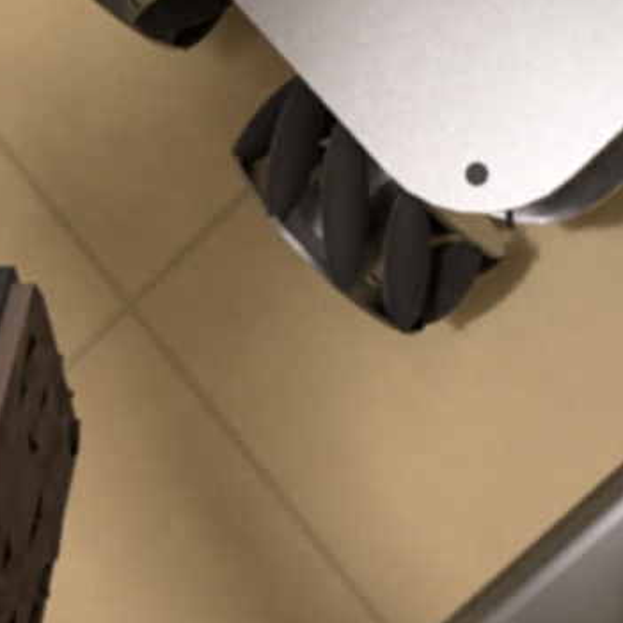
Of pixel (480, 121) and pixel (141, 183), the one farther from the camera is pixel (141, 183).
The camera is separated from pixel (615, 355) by 0.974 m.
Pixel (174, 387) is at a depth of 1.090 m.
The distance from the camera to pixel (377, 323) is 1.034 m.
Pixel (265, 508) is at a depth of 1.067 m.
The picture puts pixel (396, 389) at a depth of 1.029 m.
